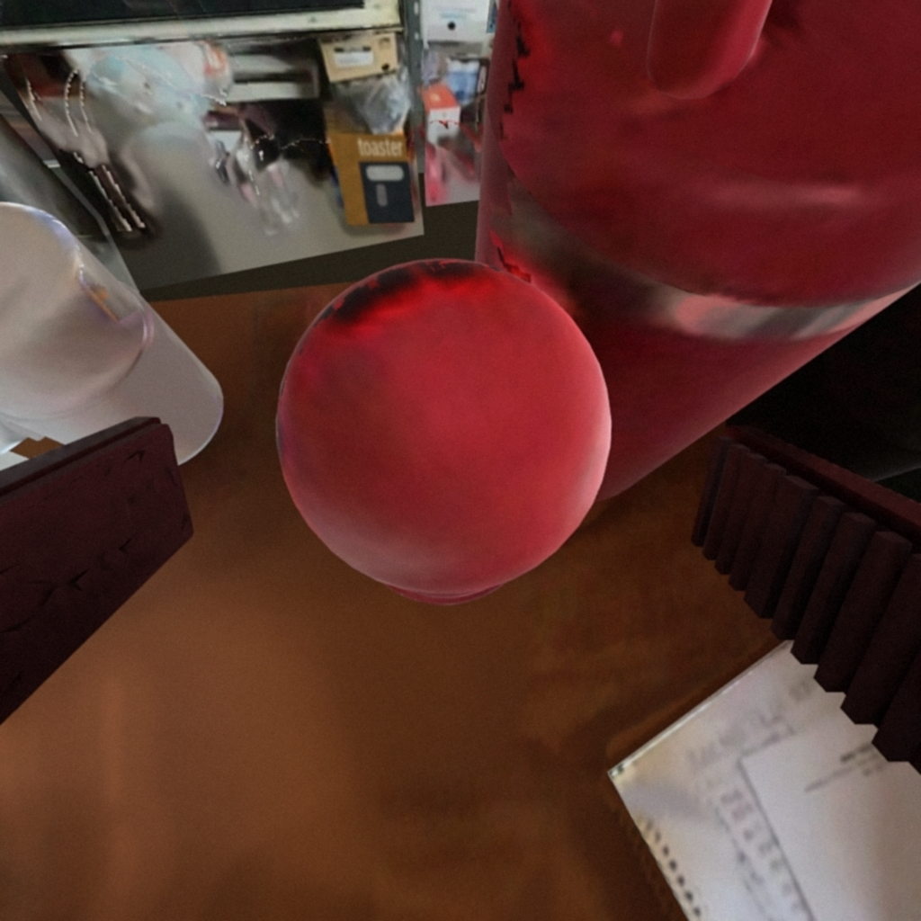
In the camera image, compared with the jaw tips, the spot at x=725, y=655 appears lower.
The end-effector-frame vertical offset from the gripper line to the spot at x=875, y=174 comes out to 4.8 cm up.
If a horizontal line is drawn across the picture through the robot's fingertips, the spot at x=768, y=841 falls below it.
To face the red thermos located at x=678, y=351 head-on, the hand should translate 5.7 cm right and 1.6 cm up.
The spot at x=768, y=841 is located 27.7 cm from the end effector's fingertips.
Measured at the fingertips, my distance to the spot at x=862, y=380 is 19.2 cm.
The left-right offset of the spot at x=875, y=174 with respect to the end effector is 6.7 cm right.
